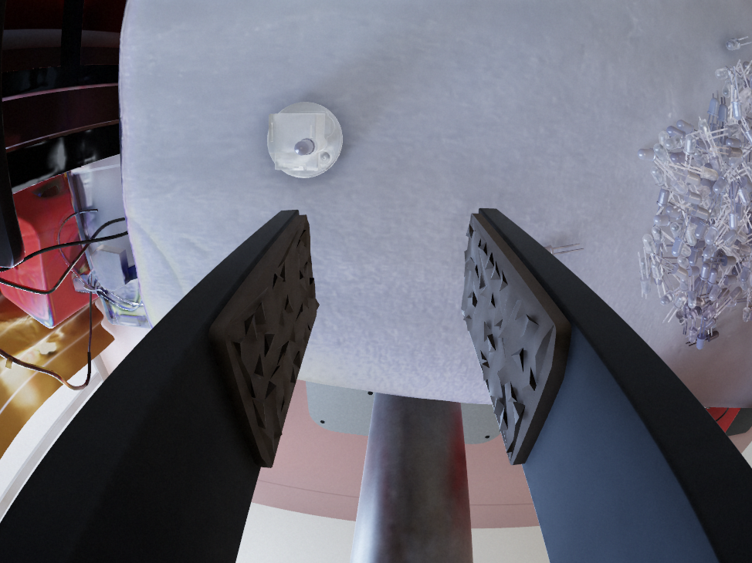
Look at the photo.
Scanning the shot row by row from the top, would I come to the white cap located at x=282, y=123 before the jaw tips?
Yes.
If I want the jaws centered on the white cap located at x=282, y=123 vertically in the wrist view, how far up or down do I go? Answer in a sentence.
It's 31 mm up.
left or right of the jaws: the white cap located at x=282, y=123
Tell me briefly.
Left, that's it.
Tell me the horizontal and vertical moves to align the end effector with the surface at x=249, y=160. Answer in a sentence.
The move is 56 mm to the left and 18 mm up.
